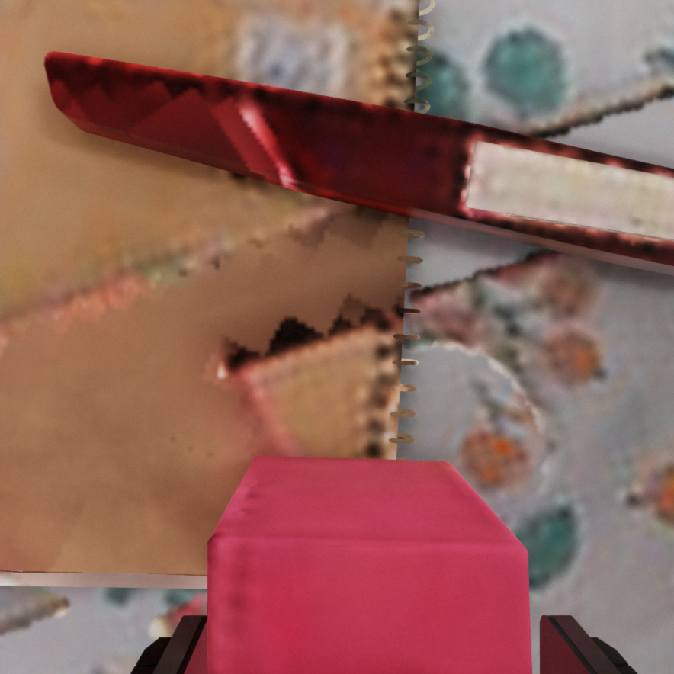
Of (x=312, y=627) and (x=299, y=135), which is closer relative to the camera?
(x=312, y=627)

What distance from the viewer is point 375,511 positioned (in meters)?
0.133

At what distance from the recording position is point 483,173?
170 millimetres

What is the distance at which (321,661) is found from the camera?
115 mm

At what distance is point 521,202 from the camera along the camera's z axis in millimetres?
171

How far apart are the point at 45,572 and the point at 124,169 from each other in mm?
142

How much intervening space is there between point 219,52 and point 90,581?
0.616 feet

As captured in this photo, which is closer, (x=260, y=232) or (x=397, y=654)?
(x=397, y=654)

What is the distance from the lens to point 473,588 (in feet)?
0.378

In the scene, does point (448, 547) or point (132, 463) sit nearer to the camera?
point (448, 547)

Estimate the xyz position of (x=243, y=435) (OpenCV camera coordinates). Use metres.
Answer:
(-0.032, 0.034, 0.183)

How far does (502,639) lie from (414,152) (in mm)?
135

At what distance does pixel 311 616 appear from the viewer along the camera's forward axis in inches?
4.50

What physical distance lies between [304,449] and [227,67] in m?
0.134

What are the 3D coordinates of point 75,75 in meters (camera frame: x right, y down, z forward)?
(-0.080, -0.080, 0.159)

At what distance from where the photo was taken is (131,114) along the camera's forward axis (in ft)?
0.528

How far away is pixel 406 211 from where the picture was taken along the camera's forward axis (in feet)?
0.578
